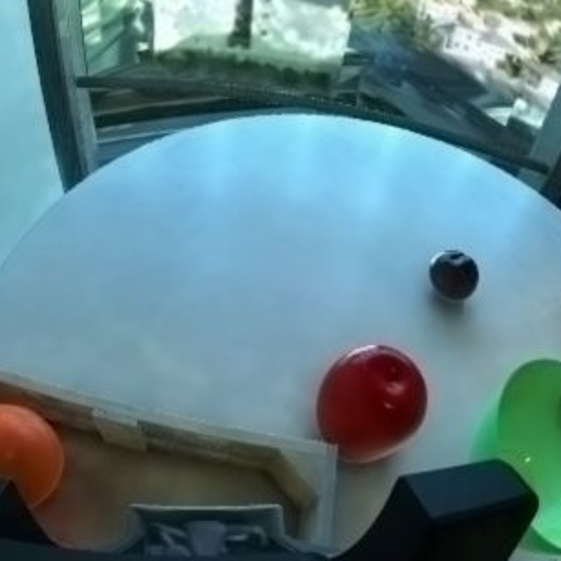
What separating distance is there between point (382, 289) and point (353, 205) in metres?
0.136

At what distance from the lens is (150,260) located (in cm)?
39.8

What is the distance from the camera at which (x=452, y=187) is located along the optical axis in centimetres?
59.1

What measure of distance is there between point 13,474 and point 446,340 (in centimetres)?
37.8

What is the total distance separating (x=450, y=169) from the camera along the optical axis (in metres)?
0.632

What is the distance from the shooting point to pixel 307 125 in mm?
645

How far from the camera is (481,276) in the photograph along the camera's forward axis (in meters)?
0.464

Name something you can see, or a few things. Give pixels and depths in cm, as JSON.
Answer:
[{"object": "red apple", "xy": [368, 382], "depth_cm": 25.4}]

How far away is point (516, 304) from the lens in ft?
1.456

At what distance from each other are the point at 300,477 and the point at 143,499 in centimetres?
10.9

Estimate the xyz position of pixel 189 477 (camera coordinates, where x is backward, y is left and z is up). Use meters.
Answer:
(-0.261, 0.060, -0.136)

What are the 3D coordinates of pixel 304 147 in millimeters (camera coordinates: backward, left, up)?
(-592, -38, 195)

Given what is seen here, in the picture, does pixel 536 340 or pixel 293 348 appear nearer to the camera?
pixel 293 348

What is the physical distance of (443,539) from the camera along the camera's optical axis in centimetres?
4.3

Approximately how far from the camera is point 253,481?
10.53 inches

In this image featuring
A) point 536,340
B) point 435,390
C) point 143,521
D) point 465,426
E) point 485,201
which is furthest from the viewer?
point 485,201

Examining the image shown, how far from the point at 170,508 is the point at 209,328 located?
0.769 feet

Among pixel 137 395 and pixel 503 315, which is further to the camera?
pixel 503 315
